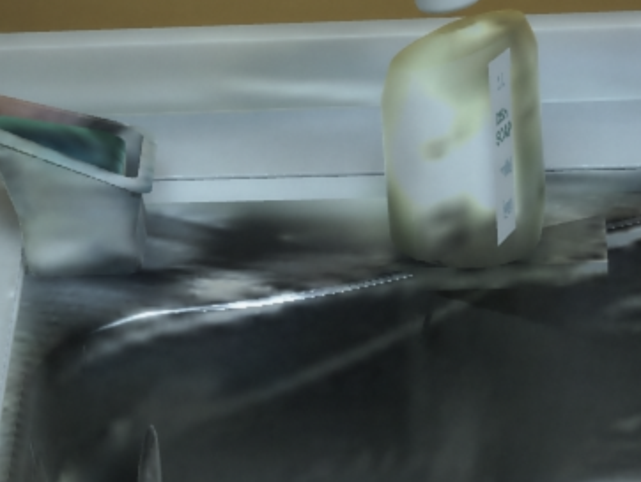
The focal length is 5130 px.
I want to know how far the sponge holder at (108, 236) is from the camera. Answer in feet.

9.0 ft

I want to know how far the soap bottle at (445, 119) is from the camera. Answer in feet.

8.9 ft

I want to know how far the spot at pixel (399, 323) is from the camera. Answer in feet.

9.0 ft

